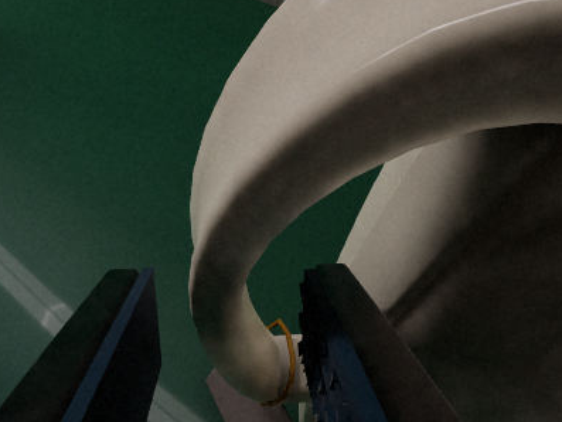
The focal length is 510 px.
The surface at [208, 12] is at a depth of 39.0 cm.
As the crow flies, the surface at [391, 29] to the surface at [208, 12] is 37.7 cm.
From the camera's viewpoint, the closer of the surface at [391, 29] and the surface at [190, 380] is the surface at [391, 29].
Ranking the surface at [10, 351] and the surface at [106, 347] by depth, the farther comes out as the surface at [10, 351].
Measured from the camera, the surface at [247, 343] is 10.6 cm away.
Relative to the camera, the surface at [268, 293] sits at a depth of 24.3 cm.
